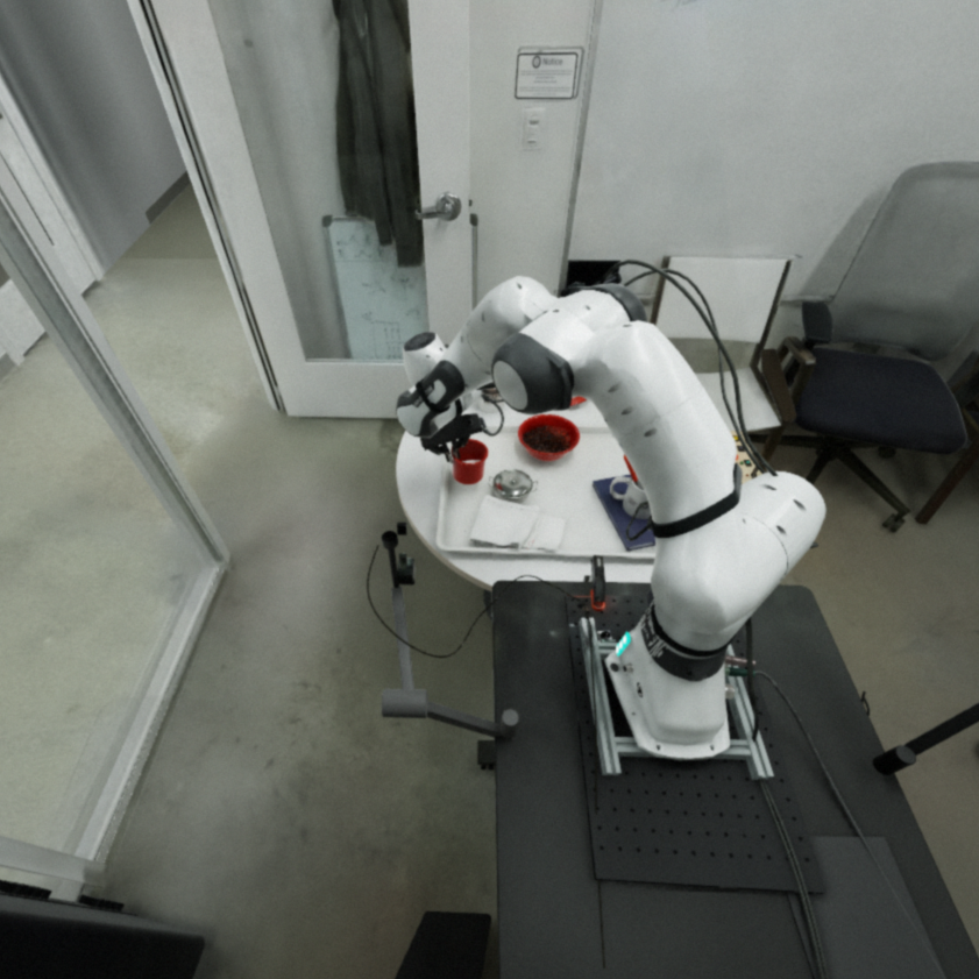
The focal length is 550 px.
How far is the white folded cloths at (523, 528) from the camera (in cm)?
131.2
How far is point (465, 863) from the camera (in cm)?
153.9
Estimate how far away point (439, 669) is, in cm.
190.3
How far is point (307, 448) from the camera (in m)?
2.643
